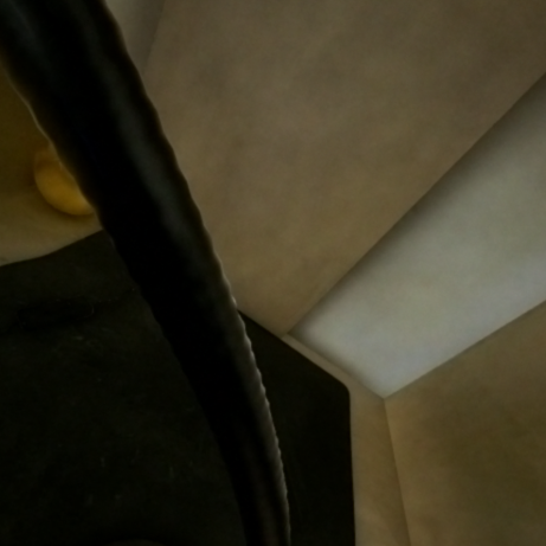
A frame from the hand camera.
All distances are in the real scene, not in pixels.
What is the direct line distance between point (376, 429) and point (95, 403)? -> The distance is about 0.363m.
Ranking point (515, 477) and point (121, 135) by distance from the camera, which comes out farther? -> point (515, 477)
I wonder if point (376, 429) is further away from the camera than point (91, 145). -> yes
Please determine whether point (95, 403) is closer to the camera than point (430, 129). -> yes
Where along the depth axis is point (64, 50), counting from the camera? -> It's roughly 0.016m from the lens.
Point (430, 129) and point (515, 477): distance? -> Approximately 0.318m.
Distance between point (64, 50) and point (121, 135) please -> Roughly 0.004m.
